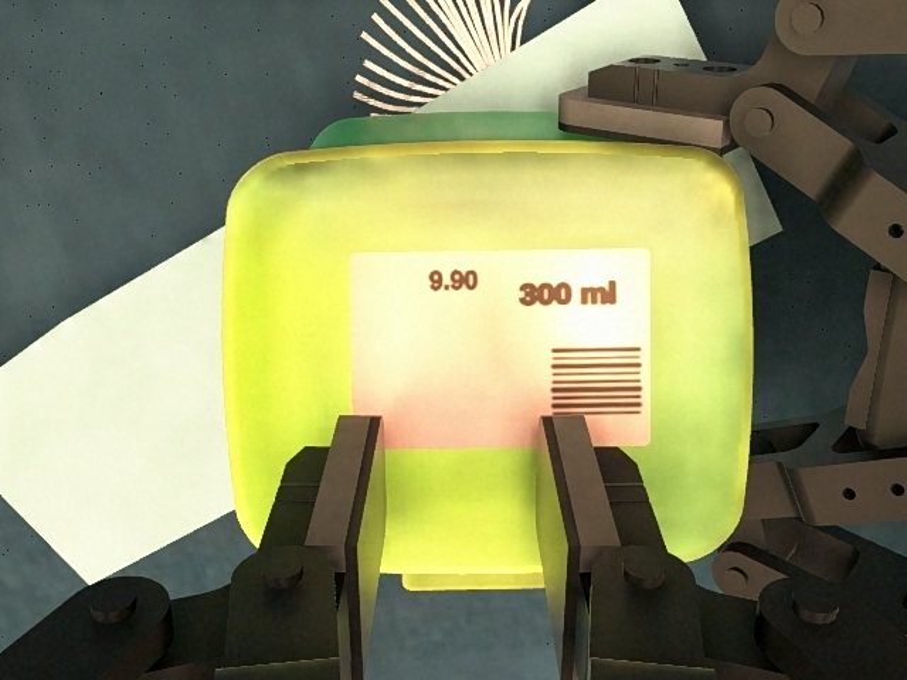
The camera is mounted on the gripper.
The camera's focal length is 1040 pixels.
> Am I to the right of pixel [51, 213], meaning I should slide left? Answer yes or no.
yes
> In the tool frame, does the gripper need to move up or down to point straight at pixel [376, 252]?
Move the gripper up.
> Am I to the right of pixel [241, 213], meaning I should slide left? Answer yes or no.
yes
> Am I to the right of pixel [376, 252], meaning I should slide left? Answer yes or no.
yes
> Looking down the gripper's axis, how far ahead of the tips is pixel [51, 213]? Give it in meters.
About 0.100 m.
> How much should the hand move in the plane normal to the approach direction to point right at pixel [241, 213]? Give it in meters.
You'd move 0.036 m left and 0.036 m up.
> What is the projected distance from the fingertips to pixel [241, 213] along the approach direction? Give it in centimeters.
I'd say 2.7 cm.
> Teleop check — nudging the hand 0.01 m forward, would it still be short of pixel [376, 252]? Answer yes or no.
yes
